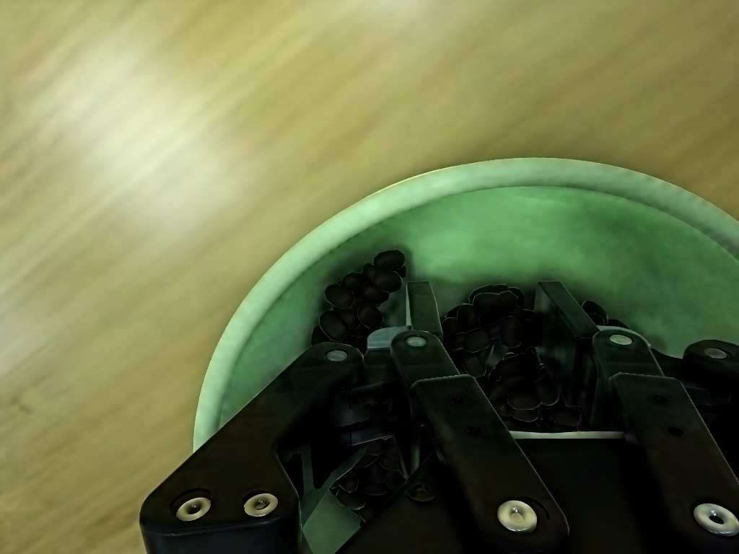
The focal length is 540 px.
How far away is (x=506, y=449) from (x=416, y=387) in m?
0.023

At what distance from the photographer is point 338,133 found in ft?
0.524

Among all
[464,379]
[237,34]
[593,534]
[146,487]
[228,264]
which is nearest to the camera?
[593,534]

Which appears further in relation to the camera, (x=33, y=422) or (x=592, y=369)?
(x=33, y=422)

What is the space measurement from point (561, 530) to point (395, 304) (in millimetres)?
107

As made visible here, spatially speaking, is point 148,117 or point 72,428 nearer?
point 148,117

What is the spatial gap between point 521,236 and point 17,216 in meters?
0.158

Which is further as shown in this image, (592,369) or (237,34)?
(237,34)

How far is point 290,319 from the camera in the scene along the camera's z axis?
163mm

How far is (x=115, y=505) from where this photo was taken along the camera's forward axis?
202 millimetres

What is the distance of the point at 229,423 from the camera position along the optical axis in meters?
0.098

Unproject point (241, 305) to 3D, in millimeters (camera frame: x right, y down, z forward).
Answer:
(-28, 6, 120)

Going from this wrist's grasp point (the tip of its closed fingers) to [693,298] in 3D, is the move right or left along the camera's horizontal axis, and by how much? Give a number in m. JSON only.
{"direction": "right", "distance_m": 0.057}

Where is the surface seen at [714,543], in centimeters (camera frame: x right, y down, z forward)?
(4.3, 3.3, 6.8)

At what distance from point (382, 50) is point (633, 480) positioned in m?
0.124

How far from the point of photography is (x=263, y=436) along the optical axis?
94 millimetres

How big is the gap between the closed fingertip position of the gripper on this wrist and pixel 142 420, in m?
0.125

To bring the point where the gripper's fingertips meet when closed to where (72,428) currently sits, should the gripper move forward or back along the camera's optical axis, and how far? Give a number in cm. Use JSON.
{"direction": "forward", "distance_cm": 2.1}

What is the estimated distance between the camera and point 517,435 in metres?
0.099

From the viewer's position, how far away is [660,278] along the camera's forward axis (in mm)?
158

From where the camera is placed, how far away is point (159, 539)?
0.076 meters

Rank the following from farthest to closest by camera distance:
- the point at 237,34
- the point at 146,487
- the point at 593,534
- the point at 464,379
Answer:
1. the point at 146,487
2. the point at 237,34
3. the point at 464,379
4. the point at 593,534

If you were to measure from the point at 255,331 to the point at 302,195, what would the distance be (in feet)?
0.154

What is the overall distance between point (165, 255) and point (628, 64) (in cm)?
15.0

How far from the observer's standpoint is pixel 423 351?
121 millimetres

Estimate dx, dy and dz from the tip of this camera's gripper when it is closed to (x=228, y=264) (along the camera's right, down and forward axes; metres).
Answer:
(-0.081, -0.014, 0.001)

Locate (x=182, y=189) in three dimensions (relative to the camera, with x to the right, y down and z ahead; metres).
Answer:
(-0.058, -0.027, 0.166)
